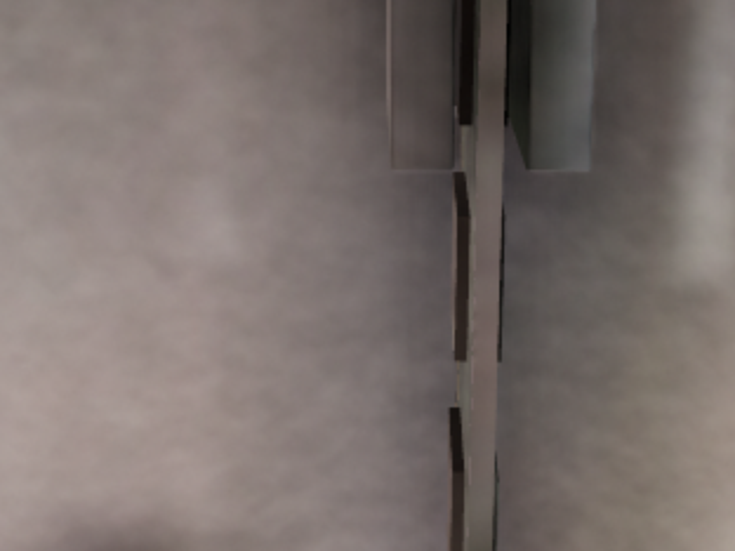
How far is the spot at (389,474) from me, looking through this camera? [inches] A rough figure will do.
Its depth is about 6 in.

What distance is the spot at (107,448) from the camera at? [inches] A rough figure will do.
Estimated at 6 in.

what's the real distance the spot at (389,474) to the spot at (107,448)
[inches] A rough figure will do.
Around 1 in, point to point.

Report the depth value at the spot at (389,304). [inches] A rough figure will do.
Close to 5 in.

What depth would a depth sensor at the camera report for the spot at (307,337)? [inches] A rough figure will do.
It's roughly 5 in from the lens.

